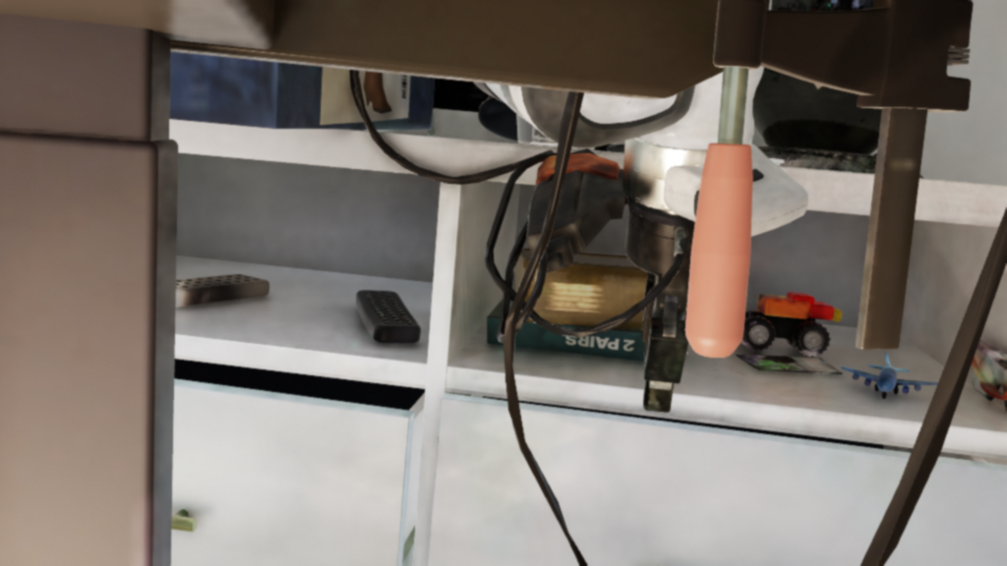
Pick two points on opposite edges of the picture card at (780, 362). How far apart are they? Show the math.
Real span ≈ 9.6 cm
Endpoints: (743, 361), (831, 365)
Apparent span = √((831 − 743)² + (365 − 361)²) = 88 px
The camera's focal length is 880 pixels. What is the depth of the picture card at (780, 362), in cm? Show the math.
Distance from the camera = focal length × real span / apparent span = 880 × 9.6 / 88 = 96.0 cm
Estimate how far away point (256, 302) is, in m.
1.02
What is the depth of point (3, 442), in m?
0.31
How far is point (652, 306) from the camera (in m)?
0.67
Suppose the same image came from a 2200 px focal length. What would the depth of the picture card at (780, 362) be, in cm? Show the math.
Distance from the camera = focal length × real span / apparent span = 2200 × 9.6 / 88 = 240.0 cm
